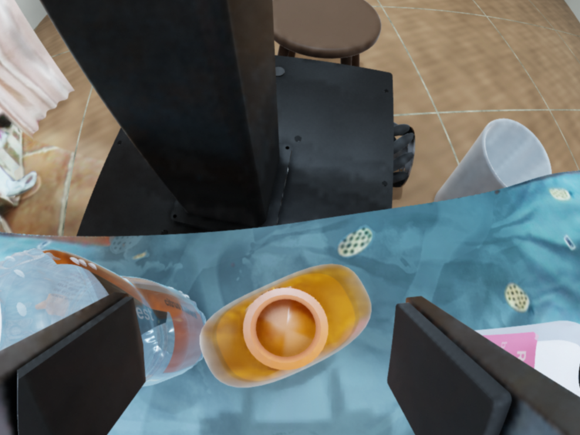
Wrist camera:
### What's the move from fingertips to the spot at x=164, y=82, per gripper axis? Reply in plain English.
The move that takes the tool tip to the spot at x=164, y=82, in its own frame, is 8.1 centimetres left, 11.4 centimetres up and 14.3 centimetres forward.

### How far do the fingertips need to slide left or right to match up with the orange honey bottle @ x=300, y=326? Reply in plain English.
The side offset from the fingertips to the orange honey bottle @ x=300, y=326 works out to 1.0 centimetres right.

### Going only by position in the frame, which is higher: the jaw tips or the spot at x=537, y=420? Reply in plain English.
In the frame, the jaw tips appear higher than the spot at x=537, y=420.

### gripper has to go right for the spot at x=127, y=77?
No.

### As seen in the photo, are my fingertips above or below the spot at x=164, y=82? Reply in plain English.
The fingertips appear below the spot at x=164, y=82 in the photo.

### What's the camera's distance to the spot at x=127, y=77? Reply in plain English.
From the lens, the spot at x=127, y=77 is about 21.2 centimetres away.

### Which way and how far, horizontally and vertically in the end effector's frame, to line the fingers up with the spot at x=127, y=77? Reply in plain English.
Aligning the claw with the spot at x=127, y=77 in the end effector's frame takes 11.3 centimetres left and 12.1 centimetres up.

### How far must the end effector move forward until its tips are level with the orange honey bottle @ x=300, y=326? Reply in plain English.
Moving straight along its axis, the tool tip reaches the level of the orange honey bottle @ x=300, y=326 after 2.7 centimetres.

